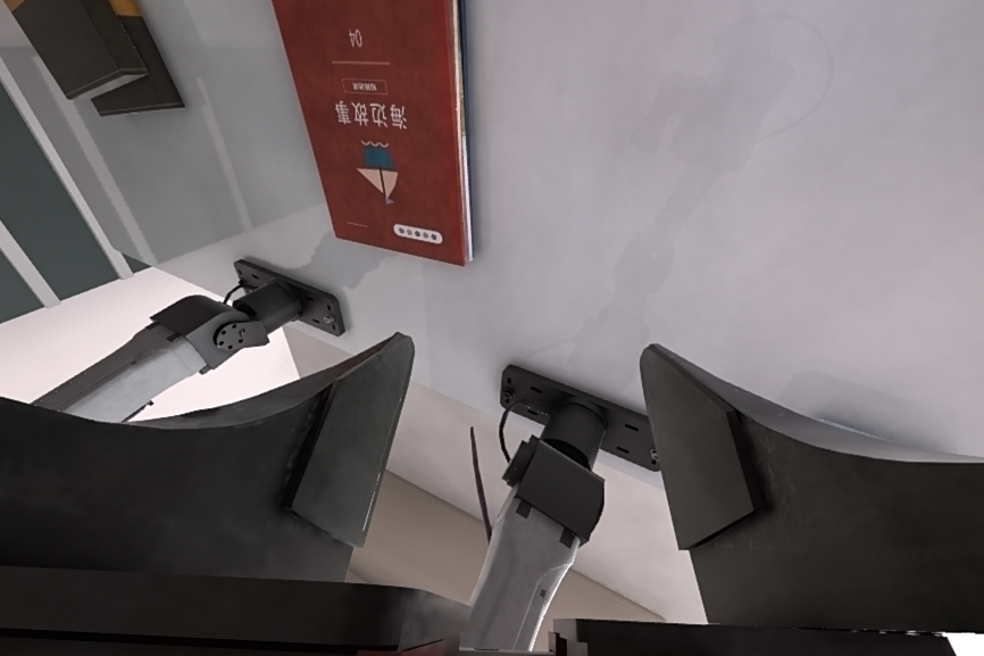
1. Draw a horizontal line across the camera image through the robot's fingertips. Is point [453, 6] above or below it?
above
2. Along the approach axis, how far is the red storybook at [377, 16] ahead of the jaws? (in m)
approx. 0.264 metres
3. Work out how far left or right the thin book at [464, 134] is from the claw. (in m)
0.055 metres to the left
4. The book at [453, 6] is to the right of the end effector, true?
nope
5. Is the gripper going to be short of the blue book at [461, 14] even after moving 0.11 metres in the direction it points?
yep
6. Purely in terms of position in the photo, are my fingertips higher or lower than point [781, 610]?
higher
